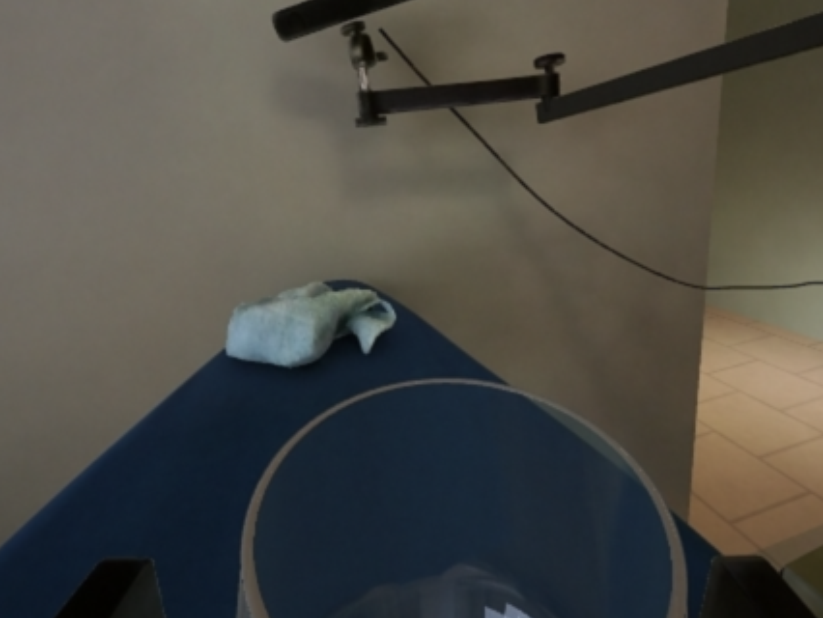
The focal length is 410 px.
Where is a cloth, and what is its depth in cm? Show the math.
Pixel: (304, 313)
Edges: (228, 338), (392, 307)
Size in pixels = √((392 - 228)² + (338 - 307)²) = 167 px
True size ≈ 14.6 cm
Distance = focal length · true size / size in pixels = 410 · 14.6 / 167 = 35.8 cm
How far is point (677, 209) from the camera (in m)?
0.756
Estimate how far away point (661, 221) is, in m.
0.752
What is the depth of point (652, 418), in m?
0.858
